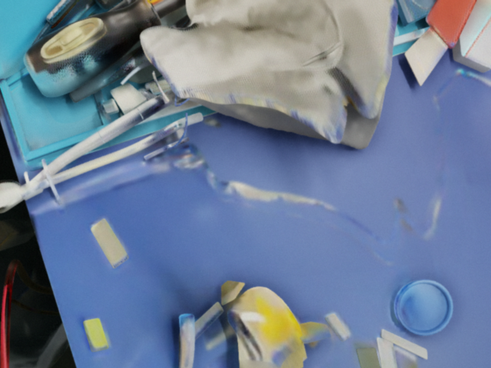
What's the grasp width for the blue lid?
3.1 cm.
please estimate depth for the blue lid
30.5 cm.
